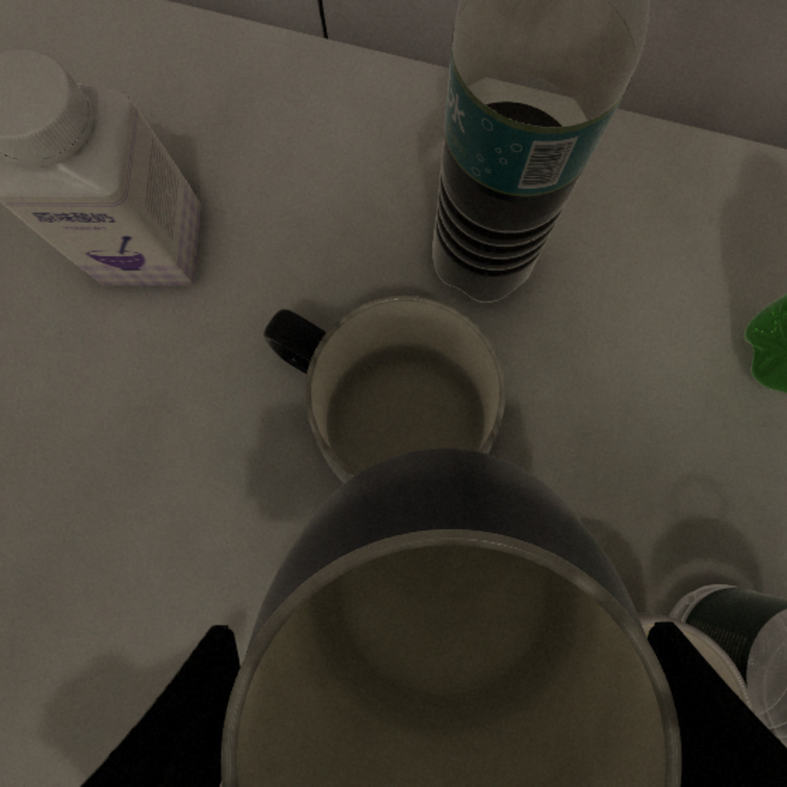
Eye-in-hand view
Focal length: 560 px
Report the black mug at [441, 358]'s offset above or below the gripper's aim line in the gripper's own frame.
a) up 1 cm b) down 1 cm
b
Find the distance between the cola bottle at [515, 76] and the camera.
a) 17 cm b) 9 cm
a
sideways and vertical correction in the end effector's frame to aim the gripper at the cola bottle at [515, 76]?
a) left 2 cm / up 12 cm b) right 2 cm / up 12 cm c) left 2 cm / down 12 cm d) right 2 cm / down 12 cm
b
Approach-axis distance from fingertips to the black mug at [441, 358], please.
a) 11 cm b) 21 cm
b
